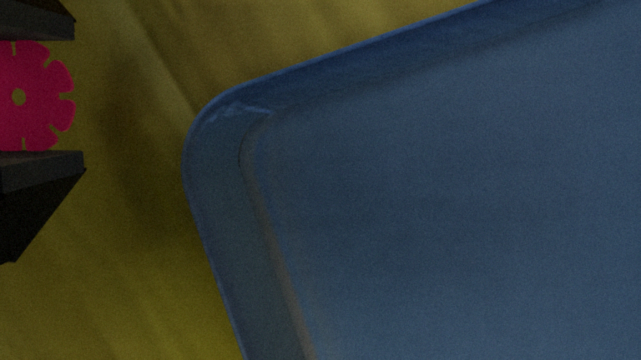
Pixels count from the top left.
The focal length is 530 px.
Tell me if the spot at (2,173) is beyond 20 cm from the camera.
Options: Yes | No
No
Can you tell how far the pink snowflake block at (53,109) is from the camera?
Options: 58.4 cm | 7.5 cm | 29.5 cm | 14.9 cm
14.9 cm
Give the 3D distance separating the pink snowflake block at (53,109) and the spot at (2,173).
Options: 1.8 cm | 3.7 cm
3.7 cm
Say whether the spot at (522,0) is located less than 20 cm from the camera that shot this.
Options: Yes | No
Yes
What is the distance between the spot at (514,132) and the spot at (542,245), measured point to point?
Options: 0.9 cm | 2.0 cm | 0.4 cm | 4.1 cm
4.1 cm
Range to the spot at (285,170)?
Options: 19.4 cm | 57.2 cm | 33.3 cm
19.4 cm
